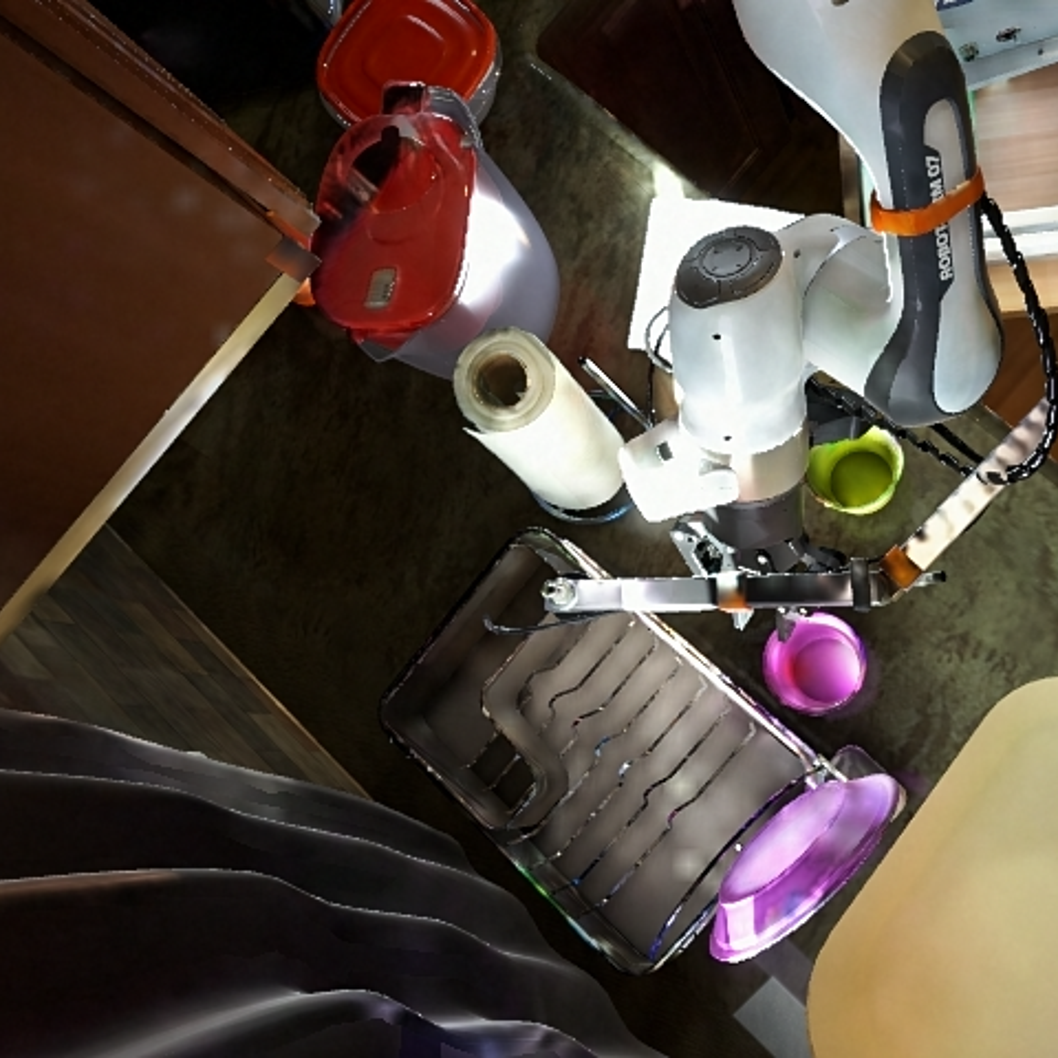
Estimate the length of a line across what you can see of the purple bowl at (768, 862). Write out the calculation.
Physical size ≈ 18.2 cm
Edges: (709, 949), (885, 773)
Apparent size = √((885 - 709)² + (949 - 773)²) = 249 px
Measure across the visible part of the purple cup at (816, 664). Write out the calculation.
Physical size ≈ 8.4 cm
Edges: (769, 688), (861, 642)
Apparent size = √((861 - 769)² + (688 - 642)²) = 103 px
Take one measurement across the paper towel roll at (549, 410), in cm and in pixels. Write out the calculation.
Physical size ≈ 9.1 cm
Edges: (500, 460), (577, 383)
Apparent size = √((577 - 500)² + (460 - 383)²) = 109 px
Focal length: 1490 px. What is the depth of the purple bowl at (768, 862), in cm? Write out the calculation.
Depth = focal length · physical size / apparent size = 1490 · 18.2 / 249 = 108.9 cm
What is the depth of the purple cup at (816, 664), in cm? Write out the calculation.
Depth = focal length · physical size / apparent size = 1490 · 8.4 / 103 = 121.5 cm
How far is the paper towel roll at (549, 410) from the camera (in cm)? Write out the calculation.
Depth = focal length · physical size / apparent size = 1490 · 9.1 / 109 = 124.4 cm
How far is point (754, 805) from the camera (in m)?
1.249
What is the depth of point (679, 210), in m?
1.386
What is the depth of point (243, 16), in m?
1.406
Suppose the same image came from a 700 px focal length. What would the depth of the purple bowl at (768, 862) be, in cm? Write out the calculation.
Depth = focal length · physical size / apparent size = 700 · 18.2 / 249 = 51.2 cm
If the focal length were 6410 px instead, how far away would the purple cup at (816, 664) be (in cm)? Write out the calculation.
Depth = focal length · physical size / apparent size = 6410 · 8.4 / 103 = 522.8 cm
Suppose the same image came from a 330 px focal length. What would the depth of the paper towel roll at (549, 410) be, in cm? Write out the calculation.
Depth = focal length · physical size / apparent size = 330 · 9.1 / 109 = 27.6 cm
